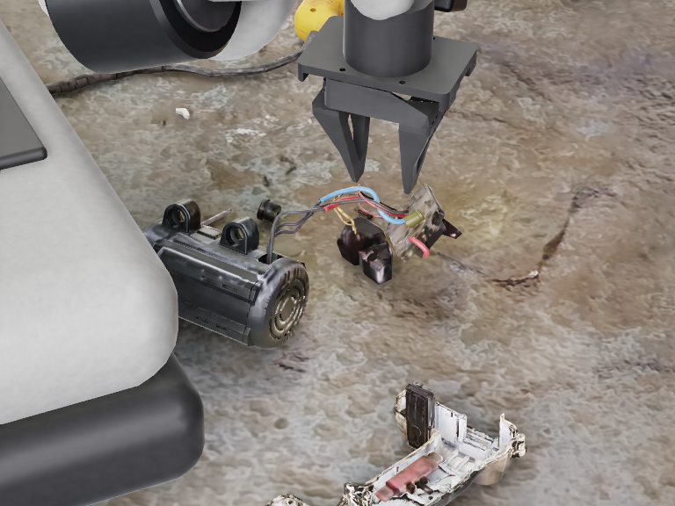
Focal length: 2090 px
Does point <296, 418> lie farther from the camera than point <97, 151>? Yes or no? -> no
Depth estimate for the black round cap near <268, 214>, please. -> 1.51 m, roughly.
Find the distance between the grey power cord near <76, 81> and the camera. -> Roughly 1.64 m.
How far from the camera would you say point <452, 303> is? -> It's roughly 1.45 m from the lens.
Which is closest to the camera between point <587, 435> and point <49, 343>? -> Point <49, 343>, by the look of it.
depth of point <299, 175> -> Looks like 1.56 m.
